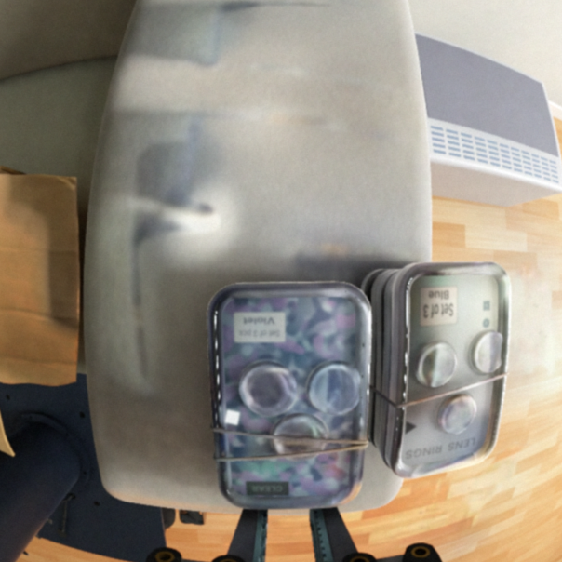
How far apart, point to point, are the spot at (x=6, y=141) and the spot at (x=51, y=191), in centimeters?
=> ~25.0 cm
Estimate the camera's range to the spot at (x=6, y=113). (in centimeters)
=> Close to 35.0 cm.
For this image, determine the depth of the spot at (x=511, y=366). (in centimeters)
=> About 92.2 cm from the camera.
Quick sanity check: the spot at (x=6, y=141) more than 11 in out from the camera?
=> yes
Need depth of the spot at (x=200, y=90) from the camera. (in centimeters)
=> 15.8 cm, roughly.
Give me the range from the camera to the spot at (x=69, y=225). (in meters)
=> About 0.273 m.
